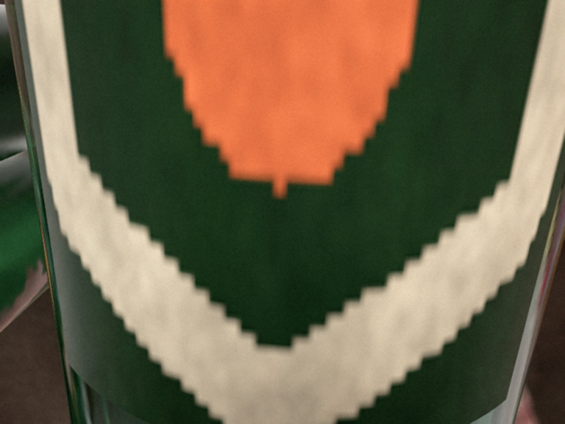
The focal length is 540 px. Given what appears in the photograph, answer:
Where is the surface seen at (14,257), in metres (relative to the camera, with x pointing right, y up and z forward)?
(-0.103, -0.017, 0.206)

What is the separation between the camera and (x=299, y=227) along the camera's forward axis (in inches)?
1.54

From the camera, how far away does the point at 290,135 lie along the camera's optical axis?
3.7 cm

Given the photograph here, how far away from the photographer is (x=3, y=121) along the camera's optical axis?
0.199 m

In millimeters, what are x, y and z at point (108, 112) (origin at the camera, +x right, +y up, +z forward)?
(-13, 7, 40)

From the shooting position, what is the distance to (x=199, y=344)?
1.77 inches

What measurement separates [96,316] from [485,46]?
0.131ft

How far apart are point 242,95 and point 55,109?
1.8 centimetres

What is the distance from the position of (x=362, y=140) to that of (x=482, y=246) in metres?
0.015

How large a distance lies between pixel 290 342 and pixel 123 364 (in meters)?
0.017

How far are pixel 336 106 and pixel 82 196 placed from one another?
2.3 centimetres

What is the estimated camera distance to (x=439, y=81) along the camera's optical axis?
0.118 feet

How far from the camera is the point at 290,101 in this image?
0.036 meters

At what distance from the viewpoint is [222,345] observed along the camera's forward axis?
1.74 inches

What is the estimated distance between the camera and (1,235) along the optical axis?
204 millimetres

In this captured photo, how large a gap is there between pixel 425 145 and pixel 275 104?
1.1 cm

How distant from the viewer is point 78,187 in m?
0.045

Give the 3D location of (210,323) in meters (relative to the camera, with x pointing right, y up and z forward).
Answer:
(-0.006, -0.009, 0.044)
